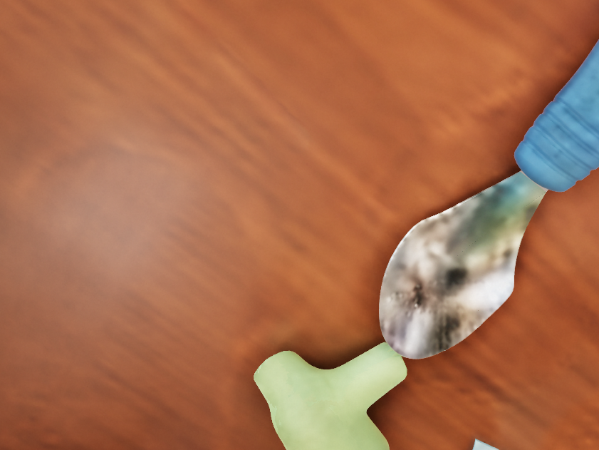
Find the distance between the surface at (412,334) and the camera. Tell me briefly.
The depth at the surface at (412,334) is 13.6 cm.
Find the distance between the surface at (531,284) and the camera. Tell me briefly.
The depth at the surface at (531,284) is 13.9 cm.
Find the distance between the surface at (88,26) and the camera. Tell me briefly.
The depth at the surface at (88,26) is 13.5 cm.
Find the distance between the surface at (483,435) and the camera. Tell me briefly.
The depth at the surface at (483,435) is 15.2 cm.
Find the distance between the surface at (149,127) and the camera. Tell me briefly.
The depth at the surface at (149,127) is 14.0 cm.
